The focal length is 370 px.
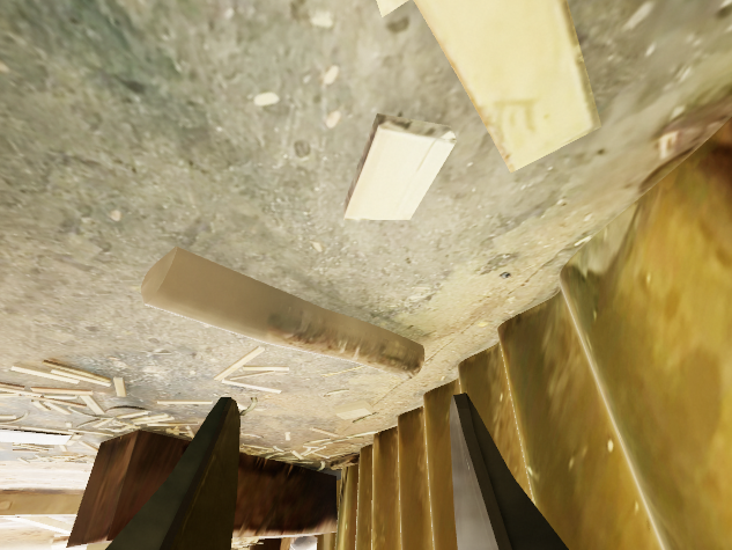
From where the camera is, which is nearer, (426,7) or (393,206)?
(426,7)

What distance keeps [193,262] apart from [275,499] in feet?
1.679

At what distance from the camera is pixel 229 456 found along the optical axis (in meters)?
0.113

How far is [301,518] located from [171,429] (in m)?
0.293

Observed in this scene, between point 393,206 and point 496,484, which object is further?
point 393,206

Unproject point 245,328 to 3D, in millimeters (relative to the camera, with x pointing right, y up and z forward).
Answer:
(-73, -32, 224)

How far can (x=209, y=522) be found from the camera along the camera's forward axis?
3.92 inches

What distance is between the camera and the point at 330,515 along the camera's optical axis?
66.7 cm

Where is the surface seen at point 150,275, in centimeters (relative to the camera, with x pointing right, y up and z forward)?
(-12.1, 0.0, 20.9)

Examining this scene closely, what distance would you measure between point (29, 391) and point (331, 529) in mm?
528

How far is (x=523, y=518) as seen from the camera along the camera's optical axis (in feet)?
0.282

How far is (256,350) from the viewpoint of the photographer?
0.305 meters

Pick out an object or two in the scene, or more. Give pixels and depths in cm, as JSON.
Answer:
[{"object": "wooden stick", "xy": [231, 302], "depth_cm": 21.3}, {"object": "offcut", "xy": [392, 175], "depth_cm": 16.7}]

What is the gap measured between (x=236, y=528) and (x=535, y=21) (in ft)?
2.010

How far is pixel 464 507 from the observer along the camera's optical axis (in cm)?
10.7

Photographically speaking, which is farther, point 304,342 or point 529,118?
point 304,342

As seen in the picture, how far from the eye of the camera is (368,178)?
0.167m

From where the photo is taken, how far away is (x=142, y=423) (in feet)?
1.374
